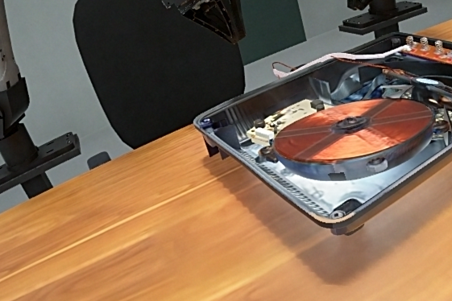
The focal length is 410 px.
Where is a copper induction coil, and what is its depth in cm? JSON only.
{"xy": [318, 138], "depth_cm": 37.3}
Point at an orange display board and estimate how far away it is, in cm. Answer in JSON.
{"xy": [440, 53], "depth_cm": 49.1}
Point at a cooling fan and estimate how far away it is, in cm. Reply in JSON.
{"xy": [433, 89], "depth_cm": 40.2}
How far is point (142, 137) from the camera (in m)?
1.037
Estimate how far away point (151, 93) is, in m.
1.006
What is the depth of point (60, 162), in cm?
63.5
